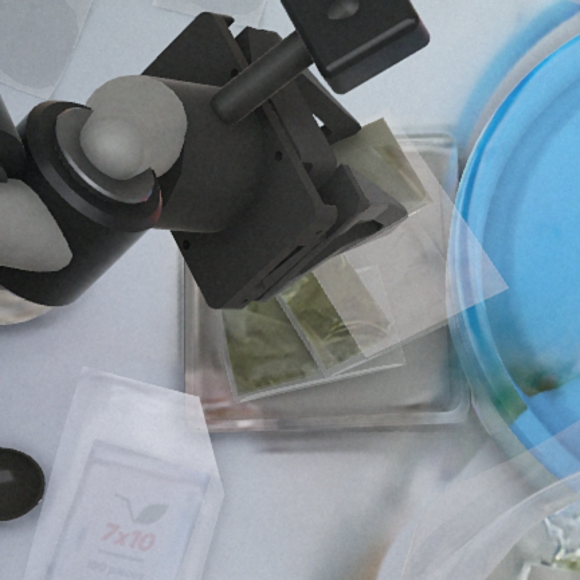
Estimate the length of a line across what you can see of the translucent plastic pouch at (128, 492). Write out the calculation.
True span: about 8.6 cm
Edges: (51, 472), (217, 516)
Apparent span = sqrt((217 - 51)^2 + (516 - 472)^2) = 172 px
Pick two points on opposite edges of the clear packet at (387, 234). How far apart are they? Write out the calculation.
True span: about 6.6 cm
Edges: (317, 278), (448, 196)
Apparent span = sqrt((448 - 317)^2 + (278 - 196)^2) = 155 px
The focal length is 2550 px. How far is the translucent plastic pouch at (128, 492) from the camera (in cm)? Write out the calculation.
Distance from the camera = focal length * true span / apparent span = 2550 * 8.6 / 172 = 127.5 cm
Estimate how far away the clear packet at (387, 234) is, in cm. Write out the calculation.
Distance from the camera = focal length * true span / apparent span = 2550 * 6.6 / 155 = 108.6 cm
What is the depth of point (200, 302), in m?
1.31
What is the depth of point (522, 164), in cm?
133.3
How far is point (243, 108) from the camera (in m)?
0.95
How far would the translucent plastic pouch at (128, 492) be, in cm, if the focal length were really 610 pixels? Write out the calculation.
Distance from the camera = focal length * true span / apparent span = 610 * 8.6 / 172 = 30.5 cm
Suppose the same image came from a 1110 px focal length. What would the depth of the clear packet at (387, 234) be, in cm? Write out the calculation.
Distance from the camera = focal length * true span / apparent span = 1110 * 6.6 / 155 = 47.3 cm
